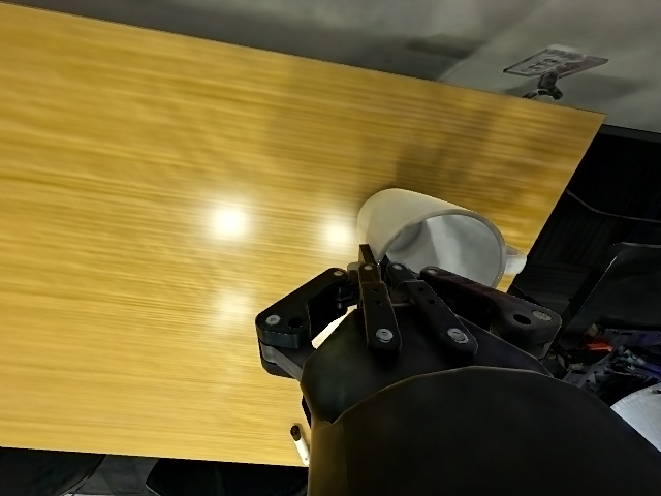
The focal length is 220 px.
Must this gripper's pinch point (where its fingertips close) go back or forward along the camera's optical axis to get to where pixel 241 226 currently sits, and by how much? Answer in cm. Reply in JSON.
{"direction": "forward", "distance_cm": 9.1}

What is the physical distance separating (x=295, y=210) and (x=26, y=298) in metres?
0.413

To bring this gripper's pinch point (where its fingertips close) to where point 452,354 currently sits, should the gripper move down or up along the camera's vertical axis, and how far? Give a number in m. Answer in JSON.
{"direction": "down", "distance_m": 0.030}

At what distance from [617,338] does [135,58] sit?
77.8 centimetres

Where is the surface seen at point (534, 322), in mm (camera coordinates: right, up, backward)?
(81, -30, -86)

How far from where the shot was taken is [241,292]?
30.6 cm

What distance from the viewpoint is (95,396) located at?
399 millimetres

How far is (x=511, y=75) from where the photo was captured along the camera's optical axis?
549 mm

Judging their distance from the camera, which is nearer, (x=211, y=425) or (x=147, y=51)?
(x=147, y=51)

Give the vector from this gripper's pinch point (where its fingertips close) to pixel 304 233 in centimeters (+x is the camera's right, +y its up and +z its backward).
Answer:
(-6.4, 2.4, -9.5)

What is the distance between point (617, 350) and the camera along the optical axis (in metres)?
0.396

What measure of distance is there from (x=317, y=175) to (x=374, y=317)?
0.194 metres

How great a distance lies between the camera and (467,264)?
0.179 meters

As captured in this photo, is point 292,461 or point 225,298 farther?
point 292,461

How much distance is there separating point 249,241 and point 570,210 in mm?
1528

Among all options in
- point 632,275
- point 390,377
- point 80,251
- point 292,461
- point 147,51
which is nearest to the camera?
point 390,377

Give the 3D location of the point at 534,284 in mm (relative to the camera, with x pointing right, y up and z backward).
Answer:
(1174, -211, -1245)

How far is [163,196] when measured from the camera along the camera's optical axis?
9.88 inches

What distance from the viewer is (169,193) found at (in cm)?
25.0

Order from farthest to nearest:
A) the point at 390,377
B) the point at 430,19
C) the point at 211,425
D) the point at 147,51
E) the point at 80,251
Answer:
the point at 211,425, the point at 430,19, the point at 80,251, the point at 147,51, the point at 390,377

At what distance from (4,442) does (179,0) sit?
0.990 meters

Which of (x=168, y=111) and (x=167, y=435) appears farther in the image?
(x=167, y=435)

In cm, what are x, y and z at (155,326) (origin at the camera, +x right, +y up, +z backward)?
(-26.8, -11.9, -33.1)

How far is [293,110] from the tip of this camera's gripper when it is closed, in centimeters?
16.4

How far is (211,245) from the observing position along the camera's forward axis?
10.87 inches

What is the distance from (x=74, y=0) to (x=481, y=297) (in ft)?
3.095

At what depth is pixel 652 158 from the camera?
97.8cm
